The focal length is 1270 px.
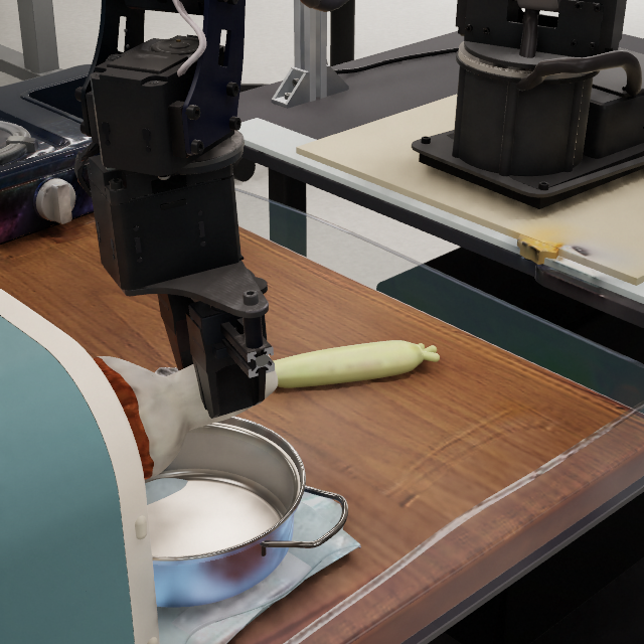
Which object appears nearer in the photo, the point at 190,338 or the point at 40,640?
the point at 40,640

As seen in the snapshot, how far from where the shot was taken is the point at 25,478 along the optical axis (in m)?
0.350

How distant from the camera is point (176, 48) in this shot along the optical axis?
437mm

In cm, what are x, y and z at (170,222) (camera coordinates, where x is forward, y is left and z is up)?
(45.2, 5.4, 3.5)

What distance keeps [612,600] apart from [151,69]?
38.48 inches

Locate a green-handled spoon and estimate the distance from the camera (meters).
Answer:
(302,369), 0.642 meters

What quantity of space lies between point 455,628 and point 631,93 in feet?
1.853

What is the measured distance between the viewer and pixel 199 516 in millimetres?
539

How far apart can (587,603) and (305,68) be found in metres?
0.595

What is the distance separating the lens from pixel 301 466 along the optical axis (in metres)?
0.519

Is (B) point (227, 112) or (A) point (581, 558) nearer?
(B) point (227, 112)

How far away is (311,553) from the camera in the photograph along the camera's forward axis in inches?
20.47

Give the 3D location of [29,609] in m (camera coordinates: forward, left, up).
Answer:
(0.363, 0.083, -0.082)

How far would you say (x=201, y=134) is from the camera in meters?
0.423

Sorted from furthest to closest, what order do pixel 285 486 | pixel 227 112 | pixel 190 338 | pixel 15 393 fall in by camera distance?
pixel 285 486
pixel 190 338
pixel 227 112
pixel 15 393

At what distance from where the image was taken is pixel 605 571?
1255 millimetres

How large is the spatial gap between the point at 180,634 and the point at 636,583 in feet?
2.937

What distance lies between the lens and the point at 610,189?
0.869 meters
